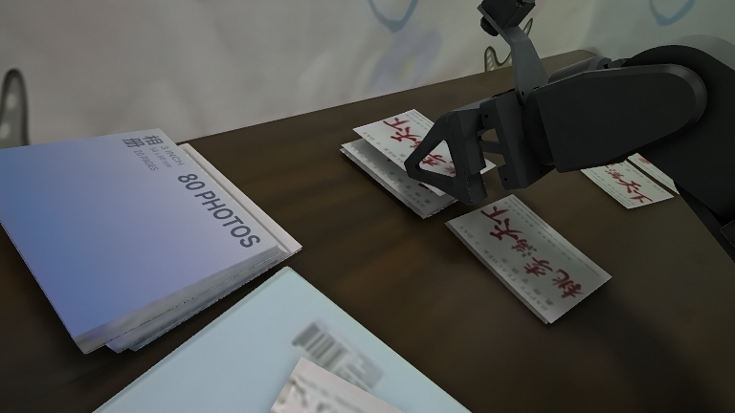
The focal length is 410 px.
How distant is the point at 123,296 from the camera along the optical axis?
0.204 metres

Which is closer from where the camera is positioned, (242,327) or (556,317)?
(242,327)

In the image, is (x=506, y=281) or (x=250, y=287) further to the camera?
(x=506, y=281)

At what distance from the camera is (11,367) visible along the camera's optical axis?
0.670ft

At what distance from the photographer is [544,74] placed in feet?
0.991

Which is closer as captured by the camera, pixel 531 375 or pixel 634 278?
pixel 531 375

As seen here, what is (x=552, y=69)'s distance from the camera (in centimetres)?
71.4

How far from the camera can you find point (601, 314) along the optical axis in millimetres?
314

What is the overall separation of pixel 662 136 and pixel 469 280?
155 millimetres

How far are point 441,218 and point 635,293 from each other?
17.2 cm

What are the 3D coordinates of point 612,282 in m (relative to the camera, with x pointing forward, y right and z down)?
(0.343, 0.207, 0.064)

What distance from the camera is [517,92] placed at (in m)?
0.279

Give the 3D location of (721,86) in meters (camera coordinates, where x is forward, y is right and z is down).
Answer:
(0.199, 0.174, -0.059)

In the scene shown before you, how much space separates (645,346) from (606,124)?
178 mm

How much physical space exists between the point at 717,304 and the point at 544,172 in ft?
0.699

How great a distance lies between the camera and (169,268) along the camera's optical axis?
227 mm

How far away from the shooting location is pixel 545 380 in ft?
0.857

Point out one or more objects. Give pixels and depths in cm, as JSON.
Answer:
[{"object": "white greeting card", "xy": [553, 283], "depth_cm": 31.9}, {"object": "blue small photo album", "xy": [69, 200], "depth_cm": 24.0}, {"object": "light blue notebook", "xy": [219, 374], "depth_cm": 20.5}]
